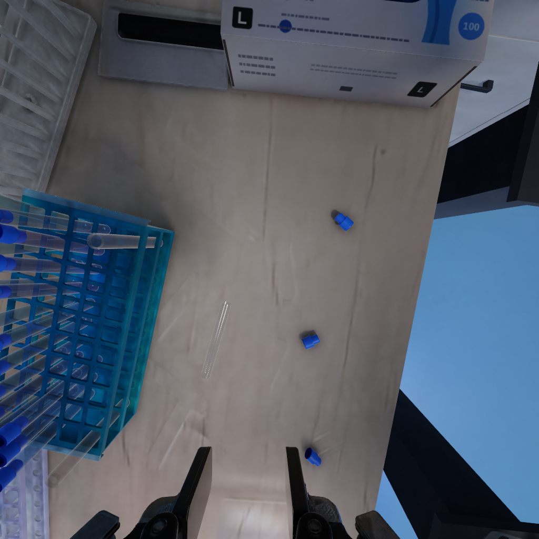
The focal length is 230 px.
- What advance is still needed to bring the fingertips level with the clear test tube located at (x=65, y=467) (centimetres)?
- About 7.6 cm
- Tell me if the clear test tube located at (x=65, y=467) is further right than the fingers.
- No
- How much approach distance remains between the fingertips and the flat grey slab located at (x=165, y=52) (centimetres)?
- About 10.1 cm
- Should the TCP slide left or right to align with the point at (x=137, y=389)?
- Left
- How much must you move, and which ways, to put your fingers on the point at (x=142, y=236) (centimetres)?
- 10.5 cm left, 14.0 cm up, 7.6 cm forward
- I'd like to know the vertical offset, gripper frame, from my fingers' line to the clear test tube located at (x=65, y=467). (Unit: centimetres)
- 6.1 cm down
